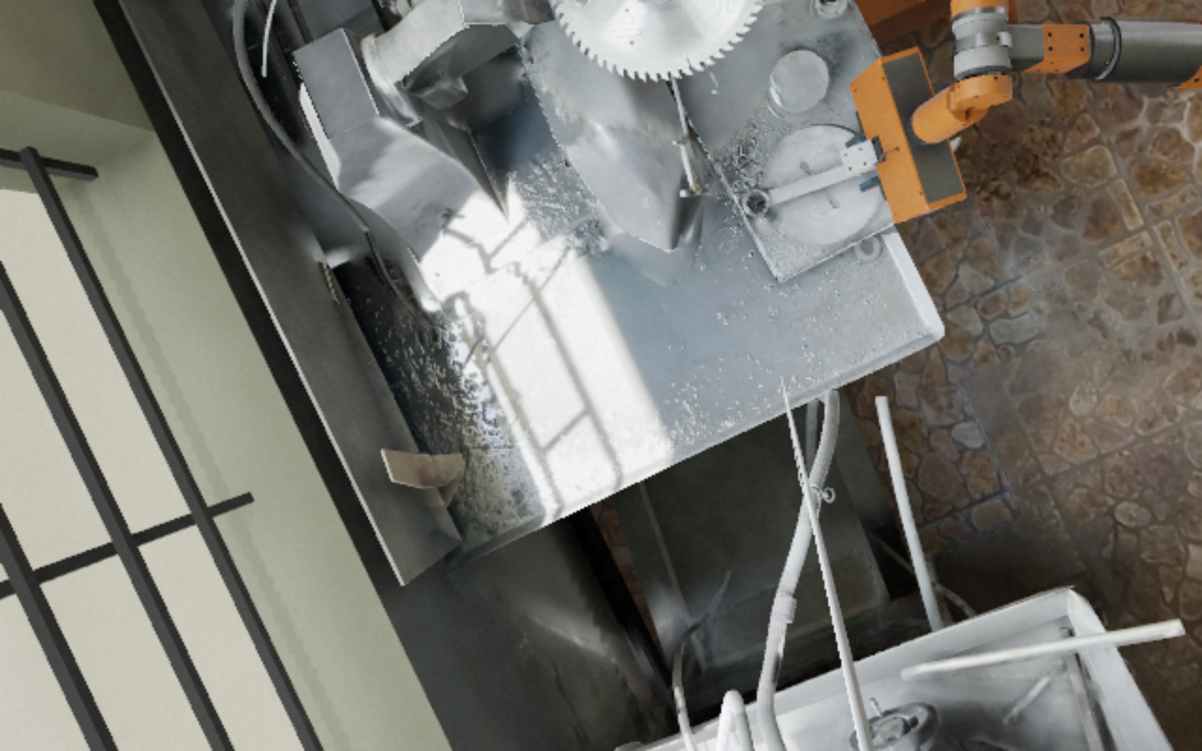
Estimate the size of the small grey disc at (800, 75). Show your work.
Real size ≈ 6.8 cm
Endpoints: (800, 51), (800, 112)
Size in the image = 112 - 51 = 61 px
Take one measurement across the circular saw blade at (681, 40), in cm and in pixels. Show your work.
Real size ≈ 16.0 cm
Endpoints: (573, 40), (741, 40)
Size in the image = 741 - 573 = 168 px
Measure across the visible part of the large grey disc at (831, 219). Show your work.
Real size ≈ 6.5 cm
Endpoints: (821, 187), (839, 240)
Size in the image = sqrt((839 - 821)^2 + (240 - 187)^2) = 56 px
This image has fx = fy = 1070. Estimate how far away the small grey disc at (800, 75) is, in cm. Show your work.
Depth = focal length * real size / size in the image = 1070 * 6.8 / 61 = 119.3 cm
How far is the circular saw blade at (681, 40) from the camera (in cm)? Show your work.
Depth = focal length * real size / size in the image = 1070 * 16.0 / 168 = 101.9 cm
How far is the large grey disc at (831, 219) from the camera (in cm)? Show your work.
Depth = focal length * real size / size in the image = 1070 * 6.5 / 56 = 124.2 cm
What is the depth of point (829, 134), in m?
1.25
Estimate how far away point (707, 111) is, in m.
1.28
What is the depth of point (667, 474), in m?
1.87
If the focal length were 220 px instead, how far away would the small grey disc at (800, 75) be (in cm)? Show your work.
Depth = focal length * real size / size in the image = 220 * 6.8 / 61 = 24.5 cm
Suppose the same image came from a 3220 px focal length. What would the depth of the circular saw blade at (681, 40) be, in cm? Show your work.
Depth = focal length * real size / size in the image = 3220 * 16.0 / 168 = 306.7 cm
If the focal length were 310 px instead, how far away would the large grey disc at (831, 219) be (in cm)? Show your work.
Depth = focal length * real size / size in the image = 310 * 6.5 / 56 = 36.0 cm
